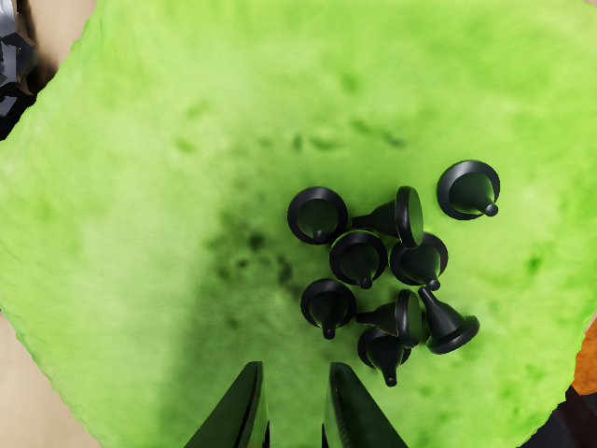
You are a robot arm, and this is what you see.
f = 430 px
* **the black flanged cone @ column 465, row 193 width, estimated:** 16 mm
